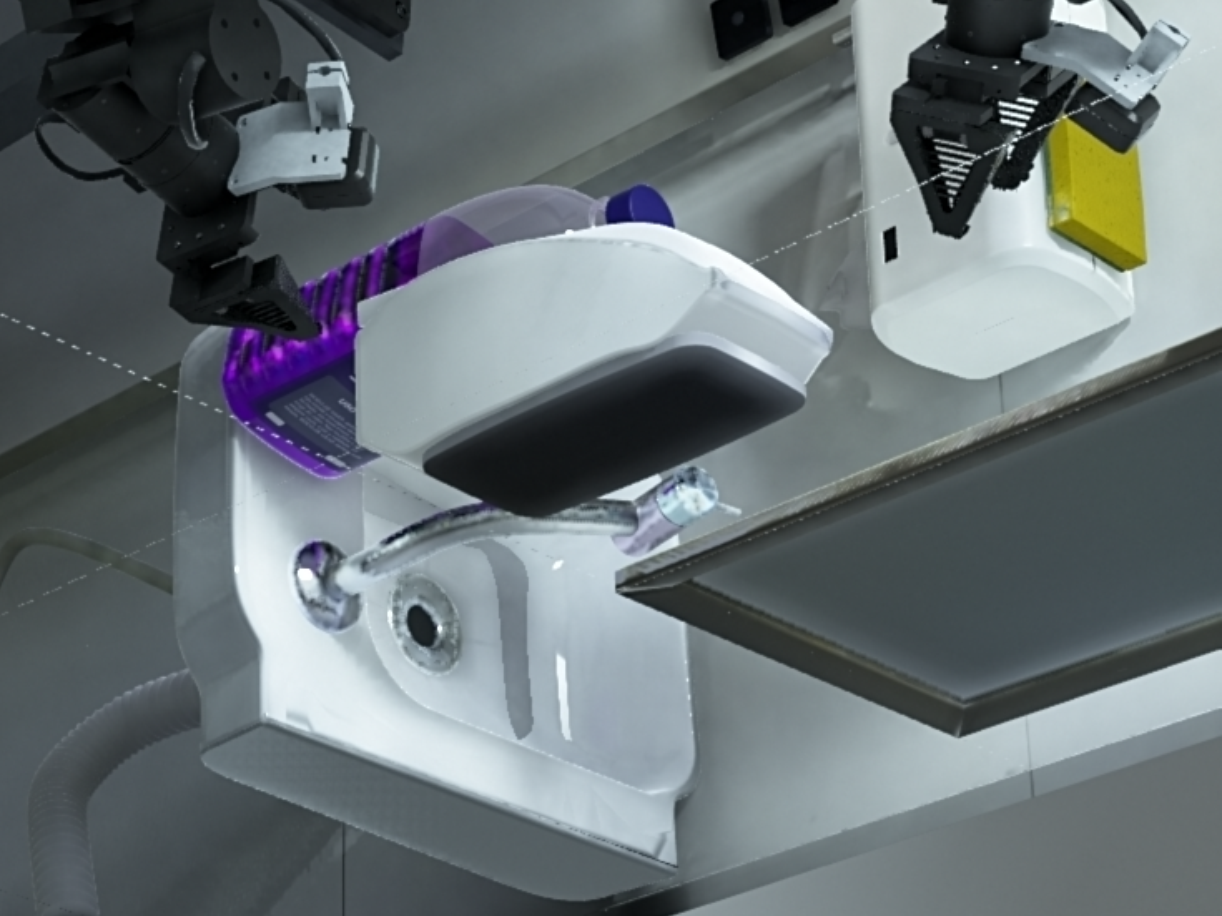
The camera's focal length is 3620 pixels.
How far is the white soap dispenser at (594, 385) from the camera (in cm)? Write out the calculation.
Real span ~ 13.7 cm
Opposite edges: (539, 238), (631, 484)
Span in the image = sqrt((631 - 539)**2 + (484 - 238)**2) = 263 px
Depth = focal length * real span / span in the image = 3620 * 13.7 / 263 = 188.6 cm
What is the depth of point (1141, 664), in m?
2.04
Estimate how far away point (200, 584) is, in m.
2.15
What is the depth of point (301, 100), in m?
2.04
